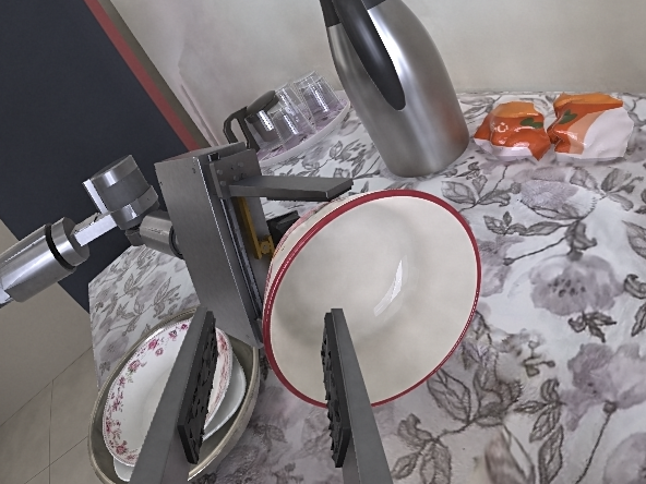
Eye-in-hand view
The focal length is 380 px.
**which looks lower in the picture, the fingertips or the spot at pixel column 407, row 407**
The spot at pixel column 407, row 407.

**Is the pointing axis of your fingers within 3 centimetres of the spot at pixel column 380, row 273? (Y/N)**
N.

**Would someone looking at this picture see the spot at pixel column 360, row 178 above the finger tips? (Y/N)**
Y.

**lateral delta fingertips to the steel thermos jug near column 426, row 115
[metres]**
Right 0.167 metres.

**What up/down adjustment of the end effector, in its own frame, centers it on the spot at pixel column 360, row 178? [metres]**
Down 0.069 metres.

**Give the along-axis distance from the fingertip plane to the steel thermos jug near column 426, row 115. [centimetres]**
Approx. 30.2 centimetres.

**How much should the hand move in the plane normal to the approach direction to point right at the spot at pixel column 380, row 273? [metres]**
Right 0.063 metres; down 0.025 metres.

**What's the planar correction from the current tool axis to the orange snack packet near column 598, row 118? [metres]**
Right 0.338 metres; up 0.066 metres.

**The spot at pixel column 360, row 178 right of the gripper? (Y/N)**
Y.

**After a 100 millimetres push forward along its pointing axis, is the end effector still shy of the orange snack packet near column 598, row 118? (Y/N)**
Y.

